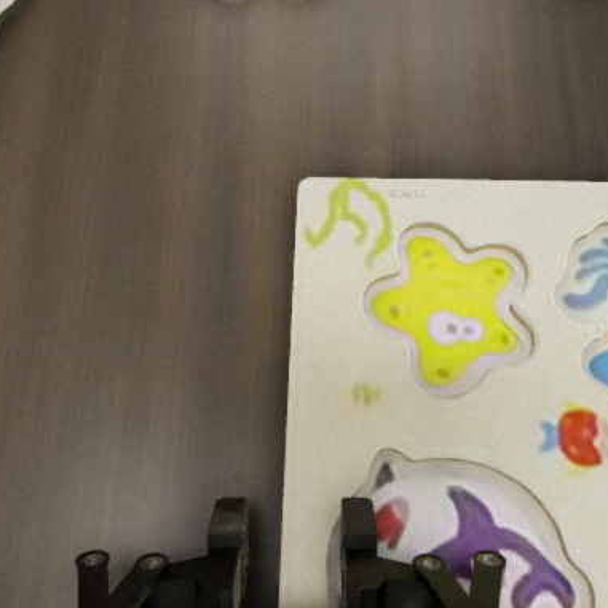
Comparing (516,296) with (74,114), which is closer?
(516,296)

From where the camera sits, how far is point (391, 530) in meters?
0.19

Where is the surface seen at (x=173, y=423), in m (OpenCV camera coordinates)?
(-0.036, 0.033, 0.202)

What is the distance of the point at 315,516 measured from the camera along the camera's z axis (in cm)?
18.5

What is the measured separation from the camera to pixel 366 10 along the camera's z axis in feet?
0.83

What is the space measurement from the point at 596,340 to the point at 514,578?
70mm

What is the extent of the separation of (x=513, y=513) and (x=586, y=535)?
0.061 ft

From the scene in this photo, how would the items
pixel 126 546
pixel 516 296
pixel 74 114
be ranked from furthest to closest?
pixel 74 114 > pixel 516 296 > pixel 126 546

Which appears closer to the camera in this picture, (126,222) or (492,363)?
(492,363)

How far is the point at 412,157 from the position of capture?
0.759 feet

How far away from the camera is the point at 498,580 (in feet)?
0.48

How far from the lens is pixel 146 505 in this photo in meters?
0.19

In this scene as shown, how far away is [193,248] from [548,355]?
10.8cm

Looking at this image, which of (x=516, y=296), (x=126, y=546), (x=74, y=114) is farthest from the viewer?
(x=74, y=114)

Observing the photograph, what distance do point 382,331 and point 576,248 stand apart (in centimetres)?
6.5

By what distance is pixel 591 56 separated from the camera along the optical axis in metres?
0.24

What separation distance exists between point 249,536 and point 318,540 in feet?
0.06

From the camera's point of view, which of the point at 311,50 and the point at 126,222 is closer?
the point at 126,222

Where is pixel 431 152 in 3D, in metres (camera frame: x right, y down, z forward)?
(0.041, -0.049, 0.232)

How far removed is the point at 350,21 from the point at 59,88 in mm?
101

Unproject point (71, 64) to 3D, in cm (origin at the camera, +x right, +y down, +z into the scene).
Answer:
(-7.9, -8.1, 24.7)

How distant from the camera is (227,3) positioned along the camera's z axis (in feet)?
0.84

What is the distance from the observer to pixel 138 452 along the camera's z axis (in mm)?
199
